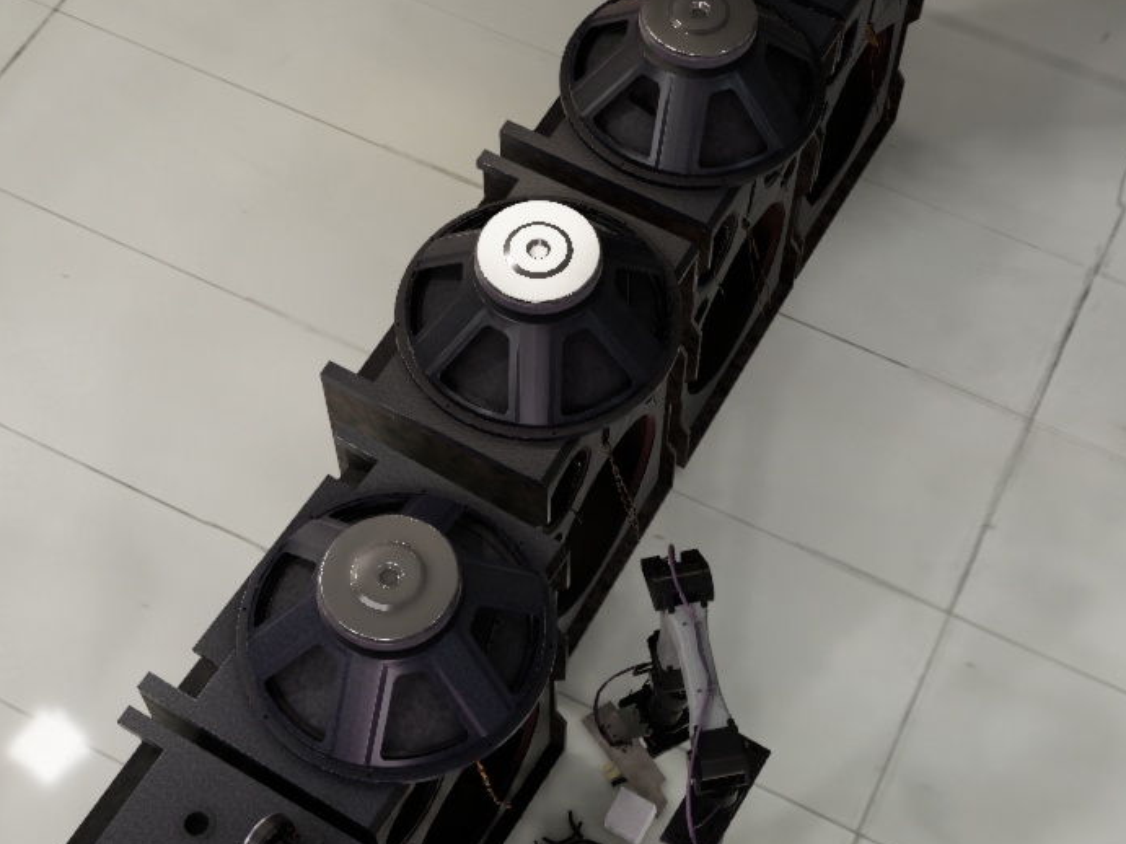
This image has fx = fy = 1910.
The span of the woofer at pixel <582, 323> from edge to edge is forty-six centimetres.
